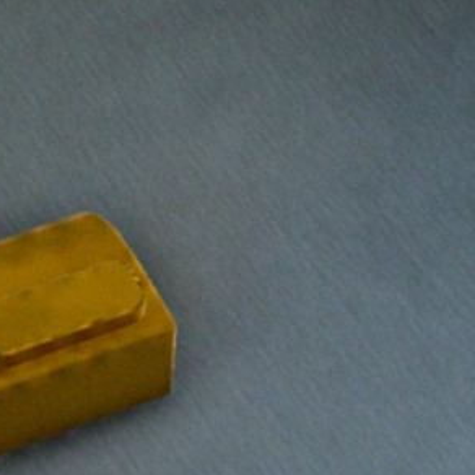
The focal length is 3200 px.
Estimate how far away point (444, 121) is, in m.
0.50
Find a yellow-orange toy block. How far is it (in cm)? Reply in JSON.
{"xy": [88, 353], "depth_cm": 45.5}
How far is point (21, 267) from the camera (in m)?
0.47
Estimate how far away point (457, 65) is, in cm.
51.2
